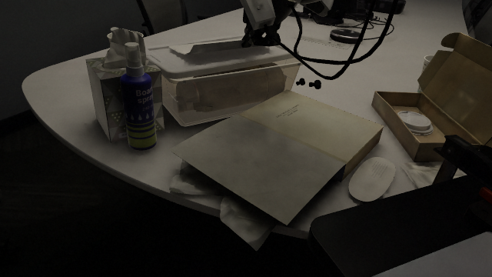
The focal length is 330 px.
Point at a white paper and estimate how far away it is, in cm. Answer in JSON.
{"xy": [205, 46], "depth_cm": 67.9}
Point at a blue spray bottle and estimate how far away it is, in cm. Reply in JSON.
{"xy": [134, 98], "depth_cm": 56.3}
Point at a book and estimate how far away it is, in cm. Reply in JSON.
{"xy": [292, 168], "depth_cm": 53.7}
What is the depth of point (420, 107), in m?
0.854
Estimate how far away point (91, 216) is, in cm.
143.0
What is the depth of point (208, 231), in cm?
140.6
